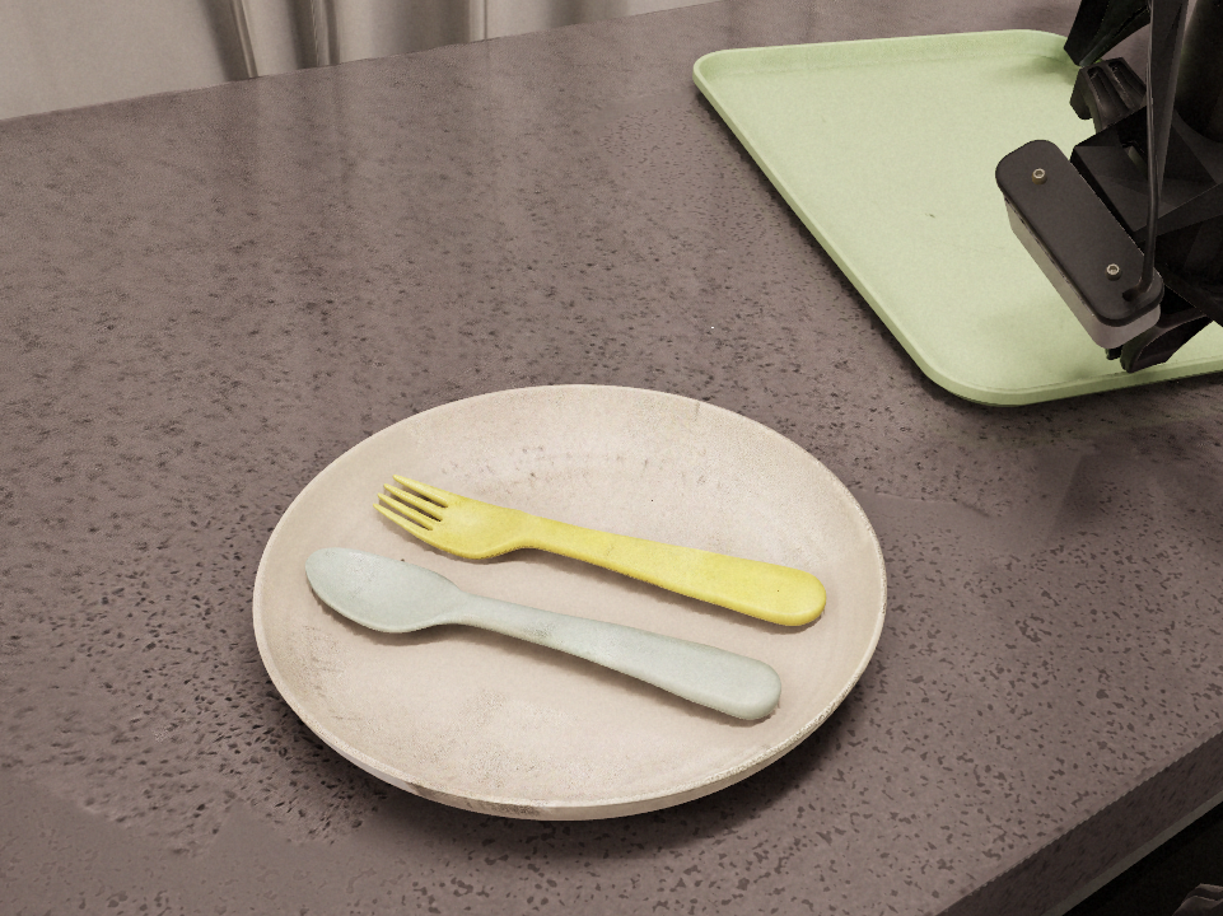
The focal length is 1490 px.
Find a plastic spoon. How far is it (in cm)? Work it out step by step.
Position in the image: (692, 669)
Opposite edges: (305, 573), (779, 699)
Size in the image = sqrt((779 - 305)^2 + (699 - 573)^2) = 490 px
Actual size: about 15.8 cm
Depth = focal length * actual size / size in the image = 1490 * 15.8 / 490 = 48.0 cm
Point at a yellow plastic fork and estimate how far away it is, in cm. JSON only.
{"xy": [508, 526], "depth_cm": 51.1}
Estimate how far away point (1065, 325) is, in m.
0.68
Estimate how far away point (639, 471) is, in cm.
54.8
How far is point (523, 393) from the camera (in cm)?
54.8
